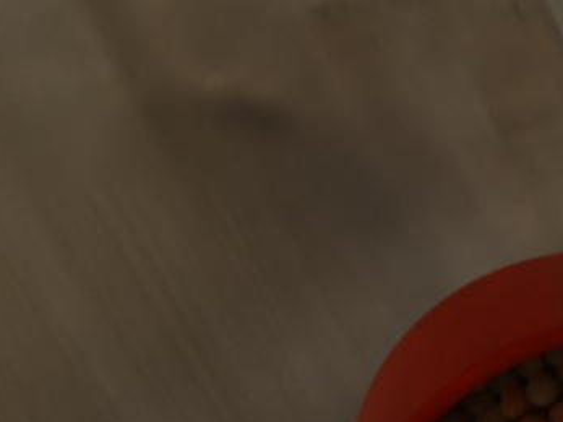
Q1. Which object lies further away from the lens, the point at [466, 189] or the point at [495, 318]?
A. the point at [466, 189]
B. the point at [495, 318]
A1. A

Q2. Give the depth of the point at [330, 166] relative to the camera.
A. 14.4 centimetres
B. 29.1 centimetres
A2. B

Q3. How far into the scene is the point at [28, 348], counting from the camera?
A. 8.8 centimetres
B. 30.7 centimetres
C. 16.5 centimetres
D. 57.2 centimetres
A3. B

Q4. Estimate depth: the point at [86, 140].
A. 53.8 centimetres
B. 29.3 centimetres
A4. B

